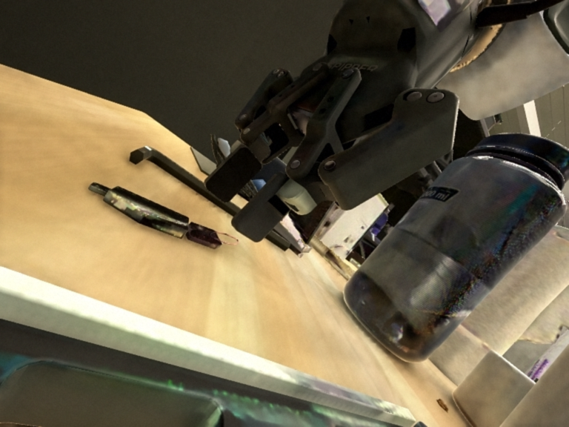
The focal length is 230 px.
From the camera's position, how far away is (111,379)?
37 mm

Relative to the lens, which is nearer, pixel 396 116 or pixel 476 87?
pixel 396 116

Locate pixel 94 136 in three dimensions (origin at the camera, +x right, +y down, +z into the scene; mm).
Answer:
(-134, -55, 159)

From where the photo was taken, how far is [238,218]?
111 millimetres

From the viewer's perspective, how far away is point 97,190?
0.101m

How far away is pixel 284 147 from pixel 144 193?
3.68 inches

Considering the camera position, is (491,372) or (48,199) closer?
(48,199)

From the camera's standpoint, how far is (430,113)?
0.086 meters

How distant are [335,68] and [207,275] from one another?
139 mm

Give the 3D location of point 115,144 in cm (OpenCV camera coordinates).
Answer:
(-13.0, -5.3, 17.3)

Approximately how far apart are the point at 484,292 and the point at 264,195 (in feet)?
0.633

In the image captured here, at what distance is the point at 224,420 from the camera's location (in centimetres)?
4.2

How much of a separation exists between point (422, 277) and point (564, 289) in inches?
8.46

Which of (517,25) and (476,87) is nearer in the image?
(517,25)

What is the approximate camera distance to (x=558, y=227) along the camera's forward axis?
0.245 metres

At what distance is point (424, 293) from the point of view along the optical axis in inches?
7.00

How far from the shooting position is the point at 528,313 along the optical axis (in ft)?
0.784
